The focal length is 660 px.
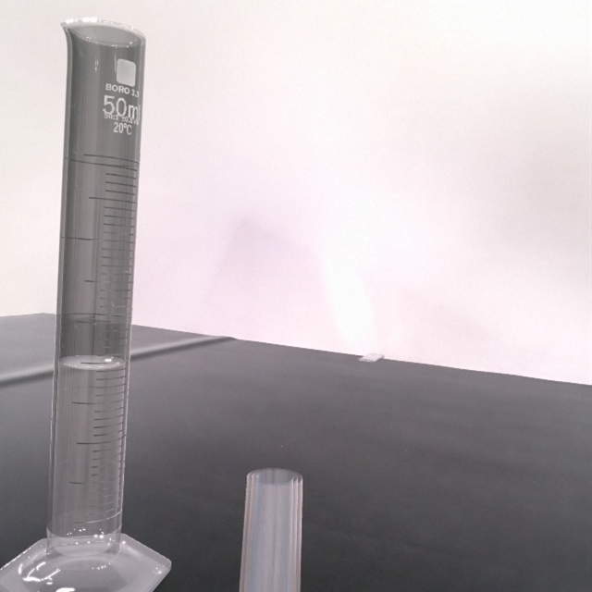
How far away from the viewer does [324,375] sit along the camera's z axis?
68.0 cm

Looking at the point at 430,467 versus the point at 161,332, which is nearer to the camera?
the point at 430,467

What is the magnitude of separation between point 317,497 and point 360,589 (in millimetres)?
93

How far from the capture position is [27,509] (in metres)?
0.308

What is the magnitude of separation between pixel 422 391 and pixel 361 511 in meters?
0.311

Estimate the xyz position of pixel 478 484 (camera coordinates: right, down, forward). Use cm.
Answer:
(10.6, 10.9, 38.4)

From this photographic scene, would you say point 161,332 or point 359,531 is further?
point 161,332

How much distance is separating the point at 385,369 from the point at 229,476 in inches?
15.45

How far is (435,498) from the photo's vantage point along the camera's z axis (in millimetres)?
357

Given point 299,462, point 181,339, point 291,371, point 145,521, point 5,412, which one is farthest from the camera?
point 181,339

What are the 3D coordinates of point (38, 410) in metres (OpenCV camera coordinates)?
(-0.185, 0.082, 0.476)

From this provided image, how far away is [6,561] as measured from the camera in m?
0.259

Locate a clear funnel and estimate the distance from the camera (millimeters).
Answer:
(269, 550), 69 millimeters

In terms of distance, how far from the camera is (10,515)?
0.984ft

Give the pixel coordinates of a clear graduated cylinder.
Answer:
(91, 367)

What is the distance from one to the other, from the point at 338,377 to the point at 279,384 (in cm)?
7.6

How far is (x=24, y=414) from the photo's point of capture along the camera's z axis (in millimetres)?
462

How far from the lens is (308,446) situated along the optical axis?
0.434 m

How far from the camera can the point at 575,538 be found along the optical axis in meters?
0.317
